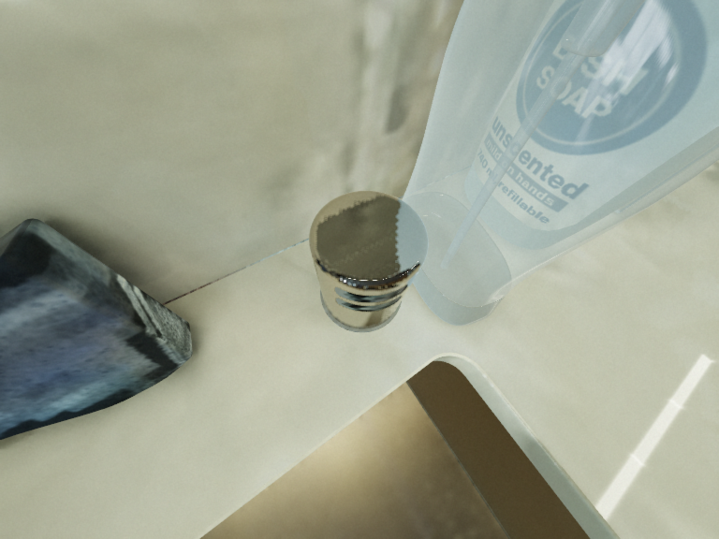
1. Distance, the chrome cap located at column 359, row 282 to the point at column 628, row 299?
The distance from the chrome cap located at column 359, row 282 to the point at column 628, row 299 is 17.1 centimeters.
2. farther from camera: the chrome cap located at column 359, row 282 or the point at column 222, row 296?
Of the chrome cap located at column 359, row 282 and the point at column 222, row 296, the one farther from the camera is the point at column 222, row 296.
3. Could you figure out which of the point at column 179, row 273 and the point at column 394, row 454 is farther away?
Looking at the point at column 179, row 273 and the point at column 394, row 454, the one further back is the point at column 394, row 454.
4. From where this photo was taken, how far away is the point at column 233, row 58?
The point at column 233, row 58 sits 6.3 centimeters from the camera.
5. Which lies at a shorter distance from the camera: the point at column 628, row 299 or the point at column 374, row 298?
Comparing the point at column 628, row 299 with the point at column 374, row 298, the nearer to the camera is the point at column 374, row 298.
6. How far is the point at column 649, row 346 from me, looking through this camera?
From the lens, the point at column 649, row 346 is about 12.2 centimeters away.
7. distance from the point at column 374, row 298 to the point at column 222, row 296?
Measured in 3D, the distance from the point at column 374, row 298 to the point at column 222, row 296 is 9.0 centimeters.
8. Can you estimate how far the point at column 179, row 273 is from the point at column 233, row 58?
The segment joining the point at column 233, row 58 and the point at column 179, row 273 has a length of 9.1 centimeters.
